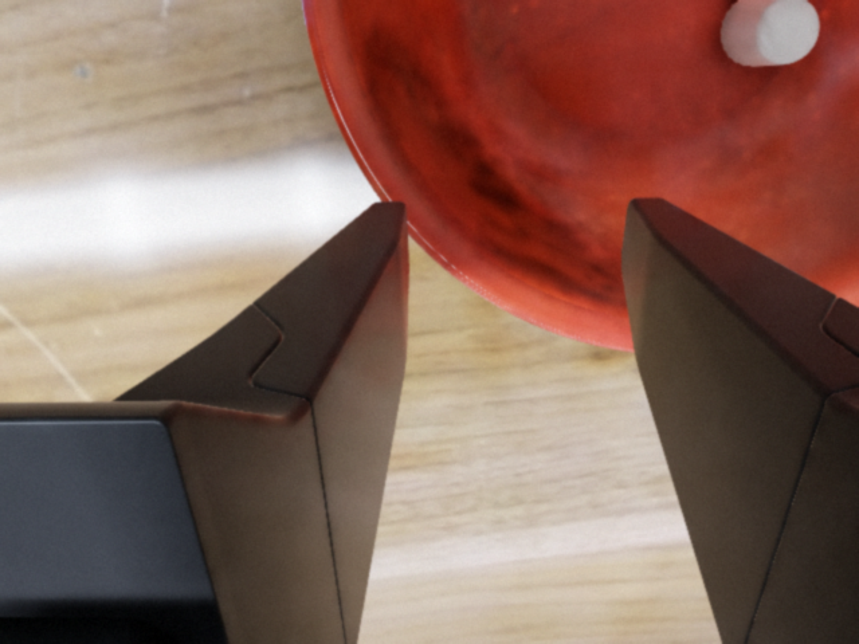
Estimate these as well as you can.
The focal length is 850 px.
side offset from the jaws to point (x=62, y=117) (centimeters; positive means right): -10.7
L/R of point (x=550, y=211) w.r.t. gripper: right
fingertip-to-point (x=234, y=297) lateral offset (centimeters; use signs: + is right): -6.7
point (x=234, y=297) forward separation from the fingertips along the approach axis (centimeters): 9.5
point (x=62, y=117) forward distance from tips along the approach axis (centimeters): 10.6
